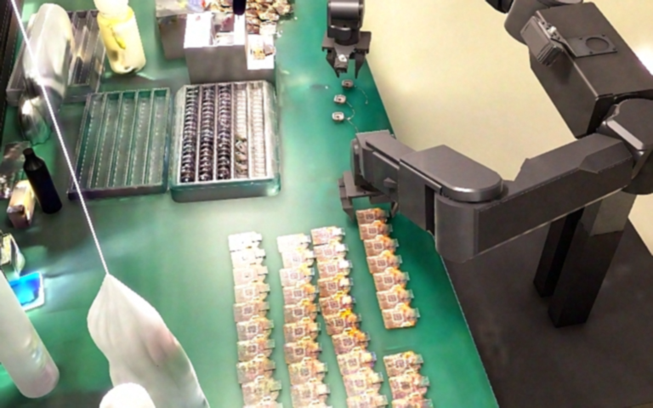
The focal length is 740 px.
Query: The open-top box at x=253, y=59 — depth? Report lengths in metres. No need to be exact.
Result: approx. 1.6 m
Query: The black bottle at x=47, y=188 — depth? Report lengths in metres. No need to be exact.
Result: approx. 1.4 m
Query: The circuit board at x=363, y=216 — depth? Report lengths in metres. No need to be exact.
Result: approx. 1.4 m
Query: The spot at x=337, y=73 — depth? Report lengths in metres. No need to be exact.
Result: approx. 1.7 m
